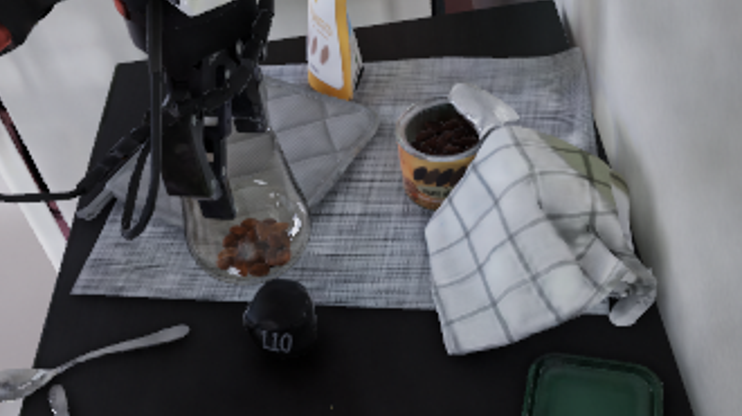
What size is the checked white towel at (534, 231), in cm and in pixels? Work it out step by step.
True size ≈ 15.7 cm
Endpoints: (429, 250), (629, 214)
Size in the image = sqrt((629 - 429)^2 + (250 - 214)^2) = 203 px
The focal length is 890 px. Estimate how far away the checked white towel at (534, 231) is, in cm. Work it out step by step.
Depth = focal length * true size / size in the image = 890 * 15.7 / 203 = 68.8 cm
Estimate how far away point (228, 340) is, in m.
0.722
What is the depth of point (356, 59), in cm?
91.3
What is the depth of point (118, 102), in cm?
98.3
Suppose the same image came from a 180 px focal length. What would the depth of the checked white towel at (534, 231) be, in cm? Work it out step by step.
Depth = focal length * true size / size in the image = 180 * 15.7 / 203 = 13.9 cm
